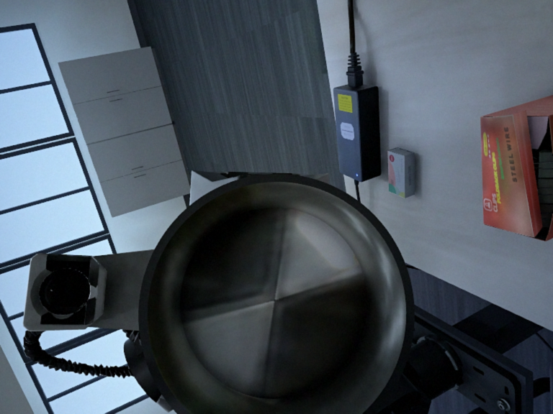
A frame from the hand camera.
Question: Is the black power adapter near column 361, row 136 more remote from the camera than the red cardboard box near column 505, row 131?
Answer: yes

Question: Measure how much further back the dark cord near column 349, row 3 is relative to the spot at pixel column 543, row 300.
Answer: Roughly 10.6 cm.

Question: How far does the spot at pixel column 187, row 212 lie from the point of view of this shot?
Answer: 11.0 cm, roughly.

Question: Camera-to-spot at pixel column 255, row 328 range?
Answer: Looks like 13.2 cm.

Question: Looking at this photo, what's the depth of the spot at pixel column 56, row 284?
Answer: It's about 20.1 cm away.

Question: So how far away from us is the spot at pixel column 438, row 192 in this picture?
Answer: Estimated at 49.1 cm.

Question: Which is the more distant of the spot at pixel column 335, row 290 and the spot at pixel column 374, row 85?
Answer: It would be the spot at pixel column 374, row 85.

